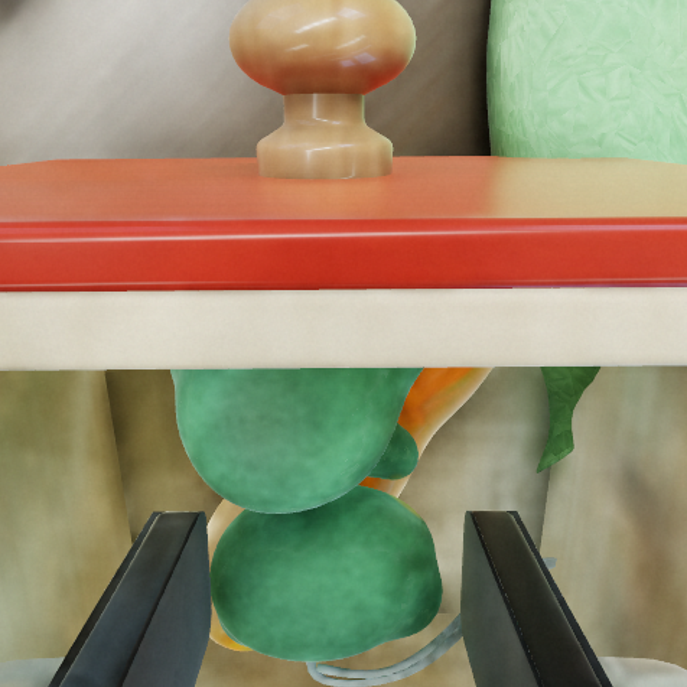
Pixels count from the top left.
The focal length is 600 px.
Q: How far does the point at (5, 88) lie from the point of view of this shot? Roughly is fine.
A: The depth is 5in.
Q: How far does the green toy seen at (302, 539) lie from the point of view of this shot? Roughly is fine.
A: The depth is 4in.
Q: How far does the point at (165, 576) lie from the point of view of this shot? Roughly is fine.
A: The depth is 3in.
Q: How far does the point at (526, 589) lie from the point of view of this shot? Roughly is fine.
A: The depth is 3in.
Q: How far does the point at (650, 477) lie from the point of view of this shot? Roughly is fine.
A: The depth is 4in.
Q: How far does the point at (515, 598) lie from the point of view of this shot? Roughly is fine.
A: The depth is 3in.
